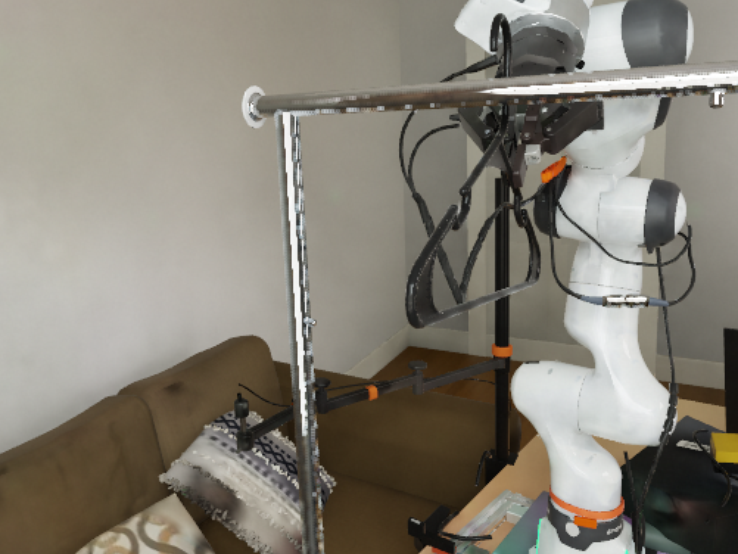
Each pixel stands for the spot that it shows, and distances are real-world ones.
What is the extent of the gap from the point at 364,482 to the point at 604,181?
4.778ft

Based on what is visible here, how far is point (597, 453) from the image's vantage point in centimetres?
128.0

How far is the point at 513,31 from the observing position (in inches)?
29.21

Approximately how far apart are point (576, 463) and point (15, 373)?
1523mm

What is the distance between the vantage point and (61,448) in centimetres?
163.6

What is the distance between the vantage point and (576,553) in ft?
4.21

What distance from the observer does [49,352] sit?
2010 millimetres

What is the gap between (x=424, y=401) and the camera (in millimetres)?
2226

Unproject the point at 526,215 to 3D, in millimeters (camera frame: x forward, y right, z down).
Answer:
(716, 149, -62)

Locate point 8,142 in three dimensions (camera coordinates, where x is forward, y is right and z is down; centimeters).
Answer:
(180.5, -103.3, -38.6)

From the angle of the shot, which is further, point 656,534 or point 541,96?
point 656,534

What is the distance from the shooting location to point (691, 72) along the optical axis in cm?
49.7

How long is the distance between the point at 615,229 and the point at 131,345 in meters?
1.74

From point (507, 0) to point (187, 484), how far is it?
145.6 cm

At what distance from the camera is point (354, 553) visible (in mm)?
1911
